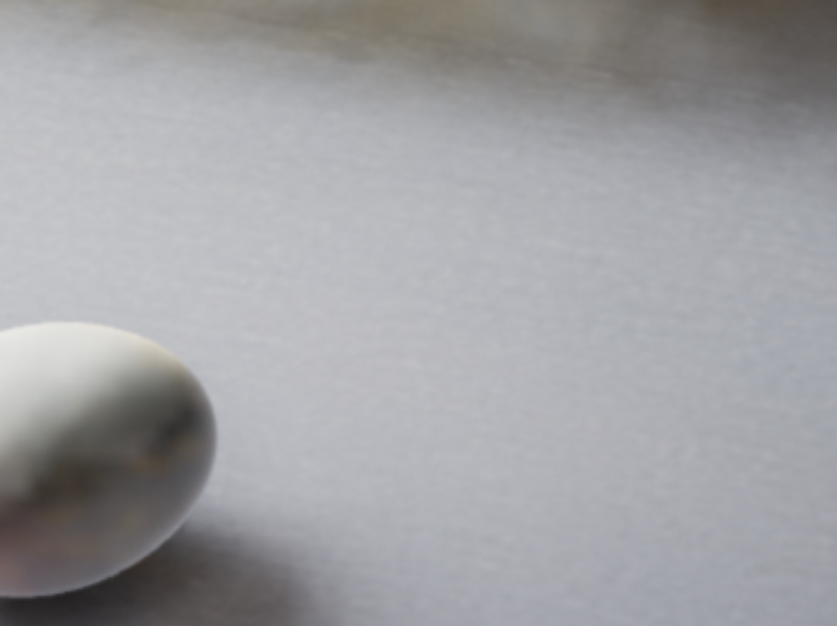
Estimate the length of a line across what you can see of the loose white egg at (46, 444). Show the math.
Actual size: about 4.1 cm
Edge pixels: (46, 322), (46, 595)
Apparent size = 595 - 322 = 273 px
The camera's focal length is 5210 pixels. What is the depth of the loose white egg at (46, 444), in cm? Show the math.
Distance = focal length * actual size / apparent size = 5210 * 4.1 / 273 = 78.2 cm
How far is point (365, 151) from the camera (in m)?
0.906
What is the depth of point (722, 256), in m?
0.875
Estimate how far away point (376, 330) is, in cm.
85.8
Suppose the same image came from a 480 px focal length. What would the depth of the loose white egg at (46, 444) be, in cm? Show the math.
Distance = focal length * actual size / apparent size = 480 * 4.1 / 273 = 7.2 cm
